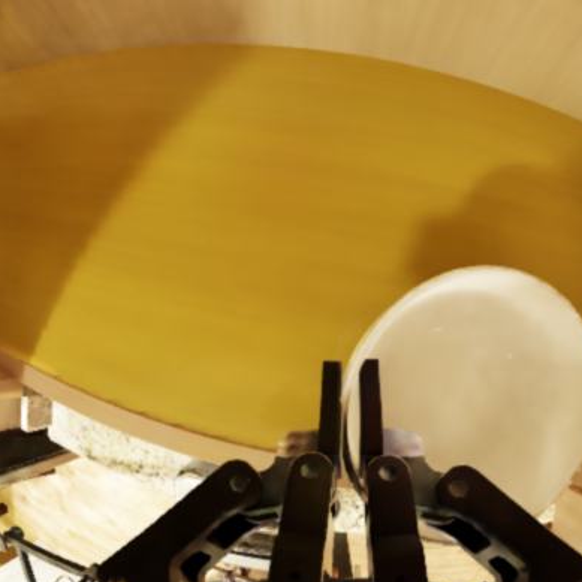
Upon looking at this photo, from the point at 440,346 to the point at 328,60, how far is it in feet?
0.716

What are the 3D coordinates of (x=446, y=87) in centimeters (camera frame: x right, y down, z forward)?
(11.2, -15.4, 20.6)

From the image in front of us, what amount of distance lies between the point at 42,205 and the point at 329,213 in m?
0.235

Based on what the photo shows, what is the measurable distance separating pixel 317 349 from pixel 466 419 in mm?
89

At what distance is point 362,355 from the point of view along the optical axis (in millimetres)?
104

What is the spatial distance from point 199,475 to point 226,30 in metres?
0.575

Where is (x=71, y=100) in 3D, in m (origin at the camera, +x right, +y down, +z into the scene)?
(-0.216, -0.166, 0.242)

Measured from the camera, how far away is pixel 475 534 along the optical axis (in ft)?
0.246

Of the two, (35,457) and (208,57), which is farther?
(35,457)

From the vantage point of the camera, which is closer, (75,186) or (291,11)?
(291,11)

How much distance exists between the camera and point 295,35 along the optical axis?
209 mm

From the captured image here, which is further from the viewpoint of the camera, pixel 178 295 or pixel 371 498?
pixel 178 295

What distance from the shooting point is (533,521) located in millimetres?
57

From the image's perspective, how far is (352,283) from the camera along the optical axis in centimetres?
19.5

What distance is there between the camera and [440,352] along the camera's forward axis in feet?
0.496

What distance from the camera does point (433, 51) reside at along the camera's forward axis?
0.190 metres

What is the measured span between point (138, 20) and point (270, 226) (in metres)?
0.223

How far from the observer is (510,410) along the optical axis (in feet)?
0.451

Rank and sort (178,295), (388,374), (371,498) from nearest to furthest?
1. (371,498)
2. (388,374)
3. (178,295)

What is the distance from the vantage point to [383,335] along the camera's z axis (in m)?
0.142

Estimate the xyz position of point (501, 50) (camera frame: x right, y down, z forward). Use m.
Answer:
(0.141, -0.170, 0.163)

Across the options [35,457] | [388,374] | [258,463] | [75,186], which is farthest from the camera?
[35,457]
